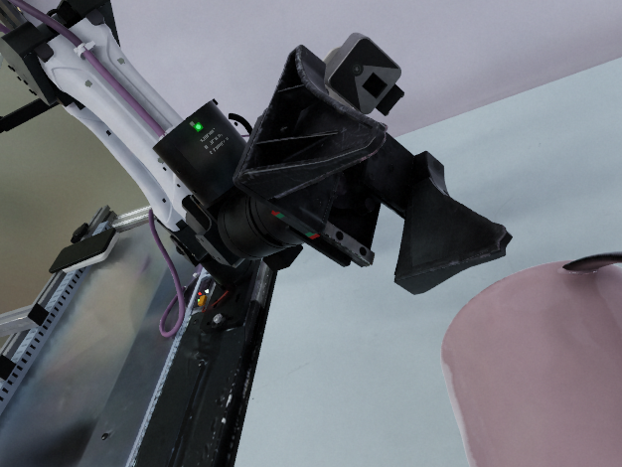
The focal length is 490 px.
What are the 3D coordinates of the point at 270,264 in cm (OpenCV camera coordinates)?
(-3.3, 2.5, 40.3)

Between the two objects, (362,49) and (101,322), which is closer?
(362,49)

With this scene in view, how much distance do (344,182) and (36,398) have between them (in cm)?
70.8

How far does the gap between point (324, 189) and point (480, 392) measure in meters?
0.157

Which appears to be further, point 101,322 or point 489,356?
point 101,322

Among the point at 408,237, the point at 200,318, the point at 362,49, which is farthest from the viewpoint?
the point at 200,318

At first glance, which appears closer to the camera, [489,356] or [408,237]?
[489,356]

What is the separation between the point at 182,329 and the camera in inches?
28.37

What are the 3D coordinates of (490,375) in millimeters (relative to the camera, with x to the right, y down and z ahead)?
(58, 46, 160)

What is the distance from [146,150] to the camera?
0.418 m

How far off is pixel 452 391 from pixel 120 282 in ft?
2.774

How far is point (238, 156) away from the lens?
0.350 metres

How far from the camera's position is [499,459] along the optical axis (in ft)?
0.479

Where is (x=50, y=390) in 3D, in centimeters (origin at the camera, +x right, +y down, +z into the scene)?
(-41.0, 24.7, 77.7)

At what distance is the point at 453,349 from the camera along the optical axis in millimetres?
184

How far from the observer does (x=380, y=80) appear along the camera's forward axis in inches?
14.08

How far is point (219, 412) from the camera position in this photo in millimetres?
572

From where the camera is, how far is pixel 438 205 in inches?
11.85

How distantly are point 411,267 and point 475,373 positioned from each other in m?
0.130

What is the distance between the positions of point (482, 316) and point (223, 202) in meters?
0.260

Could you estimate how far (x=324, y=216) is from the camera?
0.284 m

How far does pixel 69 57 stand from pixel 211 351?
0.396 metres

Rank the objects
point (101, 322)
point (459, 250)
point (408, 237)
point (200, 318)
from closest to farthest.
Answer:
point (459, 250), point (408, 237), point (200, 318), point (101, 322)
